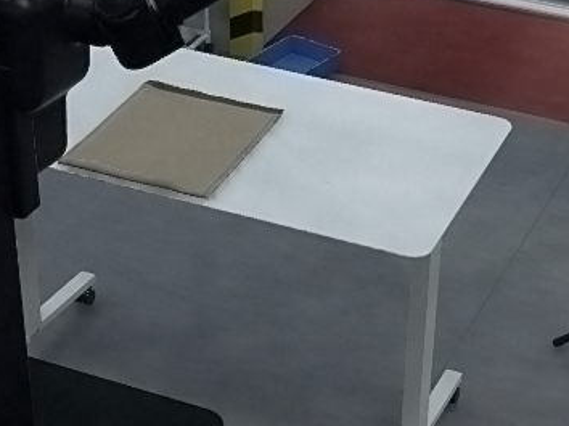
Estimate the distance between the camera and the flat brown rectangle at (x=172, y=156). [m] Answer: 3.21
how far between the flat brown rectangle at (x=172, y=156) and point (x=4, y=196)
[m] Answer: 0.63
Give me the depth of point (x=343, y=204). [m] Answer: 3.08
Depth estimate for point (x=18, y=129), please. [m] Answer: 2.59
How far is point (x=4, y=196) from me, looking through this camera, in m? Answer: 2.64
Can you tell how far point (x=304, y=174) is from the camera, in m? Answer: 3.17
